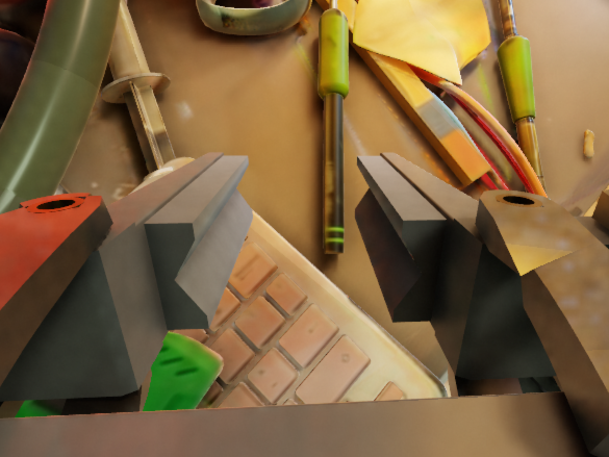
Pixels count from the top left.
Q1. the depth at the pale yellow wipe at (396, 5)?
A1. About 15.9 centimetres.

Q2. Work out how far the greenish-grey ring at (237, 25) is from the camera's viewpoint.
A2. Depth: 16.1 centimetres.

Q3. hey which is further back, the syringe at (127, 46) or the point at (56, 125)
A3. The more distant is the syringe at (127, 46).

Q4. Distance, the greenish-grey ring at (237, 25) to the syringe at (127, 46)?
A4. Just about 4.9 centimetres.

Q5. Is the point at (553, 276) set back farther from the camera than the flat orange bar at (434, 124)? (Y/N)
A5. N

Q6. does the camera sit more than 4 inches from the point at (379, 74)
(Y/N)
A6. Y

